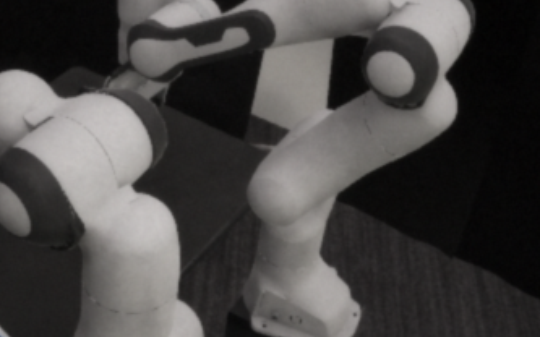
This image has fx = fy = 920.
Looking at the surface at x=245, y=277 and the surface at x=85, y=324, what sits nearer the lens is the surface at x=85, y=324.
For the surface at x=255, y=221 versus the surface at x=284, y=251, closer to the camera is the surface at x=284, y=251.
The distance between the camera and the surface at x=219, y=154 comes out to 2.1m.
